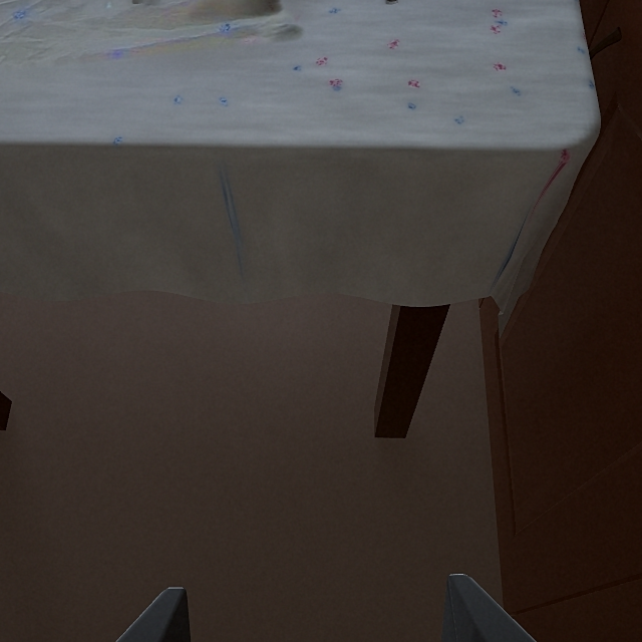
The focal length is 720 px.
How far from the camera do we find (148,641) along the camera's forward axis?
0.09 meters

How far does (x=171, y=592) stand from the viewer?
0.341 ft

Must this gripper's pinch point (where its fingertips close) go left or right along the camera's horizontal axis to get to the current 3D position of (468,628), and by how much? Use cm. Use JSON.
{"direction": "right", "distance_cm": 1.9}

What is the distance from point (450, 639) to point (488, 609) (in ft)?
0.05

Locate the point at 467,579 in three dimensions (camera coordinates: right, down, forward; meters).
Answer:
(0.021, 0.037, 0.102)

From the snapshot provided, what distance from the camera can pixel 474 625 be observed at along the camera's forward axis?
0.289ft

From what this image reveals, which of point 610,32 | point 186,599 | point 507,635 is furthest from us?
point 610,32

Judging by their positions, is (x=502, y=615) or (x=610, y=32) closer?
(x=502, y=615)

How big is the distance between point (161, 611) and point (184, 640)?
0.01m

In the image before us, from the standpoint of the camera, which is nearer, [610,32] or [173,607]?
[173,607]

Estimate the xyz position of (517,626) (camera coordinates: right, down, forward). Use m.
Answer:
(0.024, 0.037, 0.088)

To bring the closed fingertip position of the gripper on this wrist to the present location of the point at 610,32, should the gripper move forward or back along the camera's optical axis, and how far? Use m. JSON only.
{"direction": "forward", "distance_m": 0.497}

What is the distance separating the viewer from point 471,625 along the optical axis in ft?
0.29

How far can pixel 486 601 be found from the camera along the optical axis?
0.311 feet

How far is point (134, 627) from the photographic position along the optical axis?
9.3 cm

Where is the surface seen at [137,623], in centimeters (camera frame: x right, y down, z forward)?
(-2.4, 3.9, 9.4)

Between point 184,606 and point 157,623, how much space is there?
0.038 feet

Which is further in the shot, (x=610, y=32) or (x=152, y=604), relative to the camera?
(x=610, y=32)

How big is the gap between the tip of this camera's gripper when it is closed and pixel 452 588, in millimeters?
22

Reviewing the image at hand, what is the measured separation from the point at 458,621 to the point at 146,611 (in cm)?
4.2

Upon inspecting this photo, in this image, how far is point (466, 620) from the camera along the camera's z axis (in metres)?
0.09

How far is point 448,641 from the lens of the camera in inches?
4.12

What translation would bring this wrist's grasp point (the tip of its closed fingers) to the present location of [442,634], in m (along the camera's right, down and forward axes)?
(0.019, 0.003, 0.000)

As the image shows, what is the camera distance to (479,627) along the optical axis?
87 millimetres

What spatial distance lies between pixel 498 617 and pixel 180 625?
4.4 centimetres

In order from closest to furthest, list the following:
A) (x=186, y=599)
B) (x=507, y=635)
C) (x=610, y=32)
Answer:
1. (x=507, y=635)
2. (x=186, y=599)
3. (x=610, y=32)

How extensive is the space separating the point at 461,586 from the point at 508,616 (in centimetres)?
1.0
